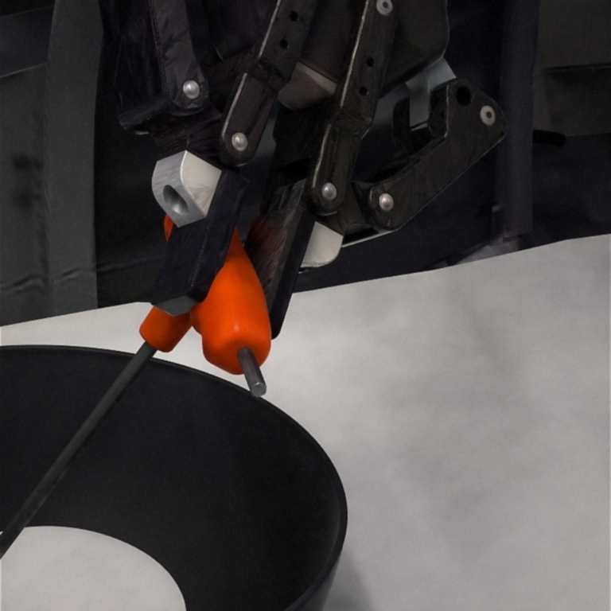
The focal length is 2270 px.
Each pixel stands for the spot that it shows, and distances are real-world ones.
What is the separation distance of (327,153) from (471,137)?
5.1cm

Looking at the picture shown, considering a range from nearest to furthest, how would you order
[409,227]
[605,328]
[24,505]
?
[24,505] → [605,328] → [409,227]

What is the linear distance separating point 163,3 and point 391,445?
21.4cm

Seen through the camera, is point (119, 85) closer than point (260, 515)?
Yes

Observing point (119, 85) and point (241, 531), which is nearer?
point (119, 85)

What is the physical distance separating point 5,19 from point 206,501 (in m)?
1.474

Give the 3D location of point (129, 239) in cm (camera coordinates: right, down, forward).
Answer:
(-13.5, -5.1, 173.5)

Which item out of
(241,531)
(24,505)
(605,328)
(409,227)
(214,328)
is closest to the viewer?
(214,328)

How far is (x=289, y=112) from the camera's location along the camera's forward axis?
64.3 centimetres

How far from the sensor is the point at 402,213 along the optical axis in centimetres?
62.7

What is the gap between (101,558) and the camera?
0.702m

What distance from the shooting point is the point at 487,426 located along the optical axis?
0.762 m

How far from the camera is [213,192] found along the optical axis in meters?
0.601

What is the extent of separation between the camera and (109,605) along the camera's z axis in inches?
27.08

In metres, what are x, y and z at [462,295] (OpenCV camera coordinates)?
(0.056, -0.004, 0.813)

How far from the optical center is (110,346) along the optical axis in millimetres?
776

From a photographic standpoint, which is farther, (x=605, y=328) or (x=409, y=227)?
(x=409, y=227)

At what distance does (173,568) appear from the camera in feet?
2.296

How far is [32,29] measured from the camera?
2.097 metres

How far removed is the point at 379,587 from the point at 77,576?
93 millimetres

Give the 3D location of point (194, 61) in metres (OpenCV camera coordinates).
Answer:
(-0.029, -0.064, 0.596)

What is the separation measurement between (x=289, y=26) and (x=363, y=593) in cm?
18.8

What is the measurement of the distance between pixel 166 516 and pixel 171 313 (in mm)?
120
